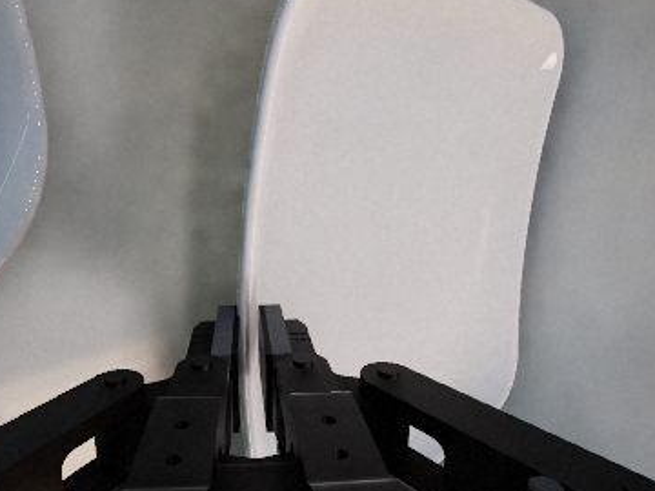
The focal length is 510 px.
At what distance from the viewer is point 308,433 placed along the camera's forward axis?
0.268 ft

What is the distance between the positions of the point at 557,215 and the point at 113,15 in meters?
0.281

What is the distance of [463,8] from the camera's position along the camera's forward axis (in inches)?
9.07

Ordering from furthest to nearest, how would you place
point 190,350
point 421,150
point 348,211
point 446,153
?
point 446,153, point 421,150, point 348,211, point 190,350

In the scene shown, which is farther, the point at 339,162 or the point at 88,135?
the point at 339,162

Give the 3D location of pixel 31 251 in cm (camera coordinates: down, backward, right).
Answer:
(0.2, -13.7, -8.5)

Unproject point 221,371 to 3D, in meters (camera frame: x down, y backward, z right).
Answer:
(0.028, -0.110, -0.024)

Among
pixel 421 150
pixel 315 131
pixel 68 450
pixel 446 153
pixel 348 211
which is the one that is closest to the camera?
pixel 68 450

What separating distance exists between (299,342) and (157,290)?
0.200 ft

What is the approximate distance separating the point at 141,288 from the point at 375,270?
4.02 inches

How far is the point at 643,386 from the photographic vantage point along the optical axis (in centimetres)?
32.4

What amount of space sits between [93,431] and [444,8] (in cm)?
20.7

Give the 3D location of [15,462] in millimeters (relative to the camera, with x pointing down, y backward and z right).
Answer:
(36, -77, -52)

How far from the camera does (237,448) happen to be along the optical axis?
0.209 metres

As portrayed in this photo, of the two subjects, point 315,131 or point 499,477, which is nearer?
point 499,477

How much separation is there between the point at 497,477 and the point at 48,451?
3.07 inches

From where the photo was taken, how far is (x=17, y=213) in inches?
4.11

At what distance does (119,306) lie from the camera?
6.27 inches

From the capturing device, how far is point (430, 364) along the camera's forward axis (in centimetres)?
28.8

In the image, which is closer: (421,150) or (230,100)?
(230,100)

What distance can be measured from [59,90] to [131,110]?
0.022 meters

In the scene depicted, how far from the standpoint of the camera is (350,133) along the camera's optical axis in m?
0.192

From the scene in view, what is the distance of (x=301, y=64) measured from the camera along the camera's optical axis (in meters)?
0.158
